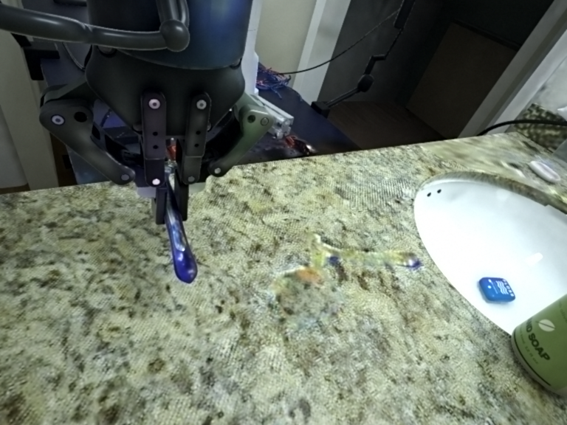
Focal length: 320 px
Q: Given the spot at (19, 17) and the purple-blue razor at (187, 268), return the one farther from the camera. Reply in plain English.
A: Looks like the purple-blue razor at (187, 268).
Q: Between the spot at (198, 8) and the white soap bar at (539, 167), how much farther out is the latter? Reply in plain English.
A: It's 0.517 meters farther away.
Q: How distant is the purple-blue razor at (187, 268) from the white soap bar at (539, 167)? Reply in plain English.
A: Around 0.740 meters, point to point.
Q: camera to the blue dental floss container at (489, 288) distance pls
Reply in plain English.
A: Its depth is about 0.557 meters.
